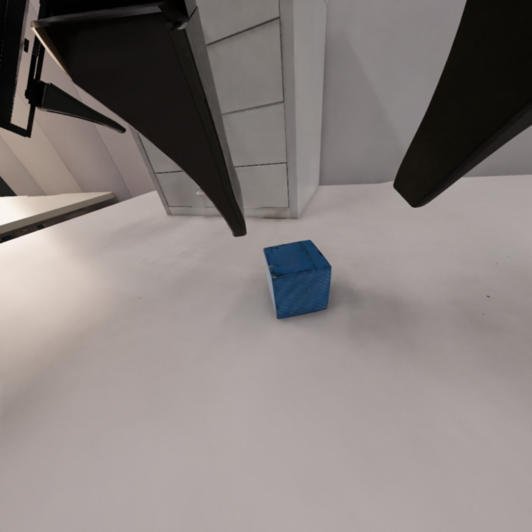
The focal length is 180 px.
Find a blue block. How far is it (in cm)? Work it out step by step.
Pixel: (298, 294)
Endpoints: (293, 242), (306, 313)
Size in pixels = √((306 - 293)² + (313 - 242)²) = 72 px
Actual size ≈ 6.9 cm
Distance from the camera = focal length · actual size / size in pixels = 180 · 6.9 / 72 = 17.2 cm
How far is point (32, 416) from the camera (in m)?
0.13
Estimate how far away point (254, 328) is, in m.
0.17
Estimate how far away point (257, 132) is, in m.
0.30
